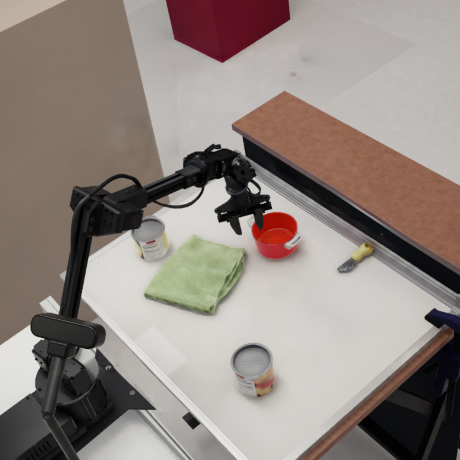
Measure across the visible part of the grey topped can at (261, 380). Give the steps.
Real size ≈ 6.2 cm
Edges: (237, 386), (275, 377)
Size in the image = √((275 - 237)² + (386 - 377)²) = 39 px
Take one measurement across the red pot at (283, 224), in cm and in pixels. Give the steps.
Real size ≈ 8.8 cm
Edges: (254, 241), (297, 225)
Size in the image = √((297 - 254)² + (241 - 225)²) = 46 px
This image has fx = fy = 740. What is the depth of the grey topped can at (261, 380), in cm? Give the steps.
Depth = focal length × real size / size in the image = 740 × 6.2 / 39 = 117.6 cm
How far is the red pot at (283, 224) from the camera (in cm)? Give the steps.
Depth = focal length × real size / size in the image = 740 × 8.8 / 46 = 141.6 cm
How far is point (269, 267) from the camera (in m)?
1.399
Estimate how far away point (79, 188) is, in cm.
108.2
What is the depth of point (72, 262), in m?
1.065
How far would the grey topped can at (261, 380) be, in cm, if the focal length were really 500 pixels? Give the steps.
Depth = focal length × real size / size in the image = 500 × 6.2 / 39 = 79.5 cm
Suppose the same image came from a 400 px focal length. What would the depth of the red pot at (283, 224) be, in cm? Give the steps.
Depth = focal length × real size / size in the image = 400 × 8.8 / 46 = 76.5 cm
